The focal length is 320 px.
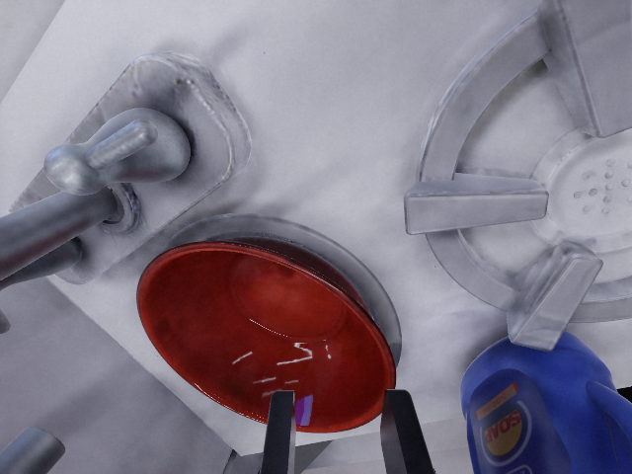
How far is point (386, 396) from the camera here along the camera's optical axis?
0.296 feet

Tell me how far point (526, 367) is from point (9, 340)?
29.1cm

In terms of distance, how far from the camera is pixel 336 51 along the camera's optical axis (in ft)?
0.41

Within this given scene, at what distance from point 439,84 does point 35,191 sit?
0.657 ft

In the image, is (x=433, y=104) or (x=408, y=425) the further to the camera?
(x=433, y=104)

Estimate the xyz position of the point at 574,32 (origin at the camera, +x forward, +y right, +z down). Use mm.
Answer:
(87, 70, -56)

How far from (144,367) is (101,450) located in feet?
0.19

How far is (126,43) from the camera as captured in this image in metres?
0.14

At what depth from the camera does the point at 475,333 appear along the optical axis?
172 millimetres

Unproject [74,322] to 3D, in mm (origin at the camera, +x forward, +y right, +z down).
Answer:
(232, -175, 62)

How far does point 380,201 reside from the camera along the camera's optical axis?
14.9 centimetres

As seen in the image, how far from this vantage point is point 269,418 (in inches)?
3.24

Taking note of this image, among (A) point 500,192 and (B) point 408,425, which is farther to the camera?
(A) point 500,192

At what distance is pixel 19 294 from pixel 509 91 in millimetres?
299

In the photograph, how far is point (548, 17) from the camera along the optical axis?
93mm

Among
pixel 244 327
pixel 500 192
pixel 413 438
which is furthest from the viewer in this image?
pixel 244 327

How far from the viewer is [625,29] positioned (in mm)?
85
